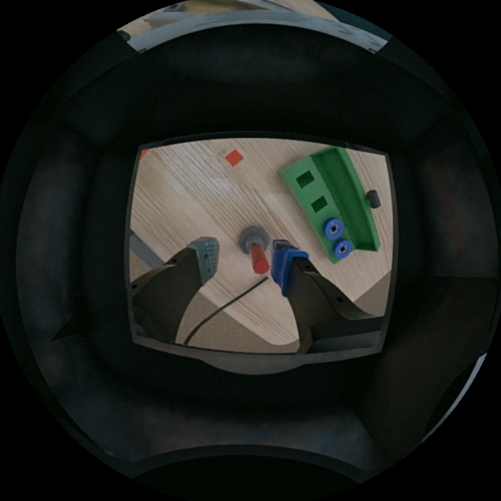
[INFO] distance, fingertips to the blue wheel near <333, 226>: 0.18 m
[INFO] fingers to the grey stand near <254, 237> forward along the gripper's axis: 0.12 m
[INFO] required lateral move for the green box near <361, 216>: Right
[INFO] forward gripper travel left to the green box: 0.12 m
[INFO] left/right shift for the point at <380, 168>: Right: 0.24 m
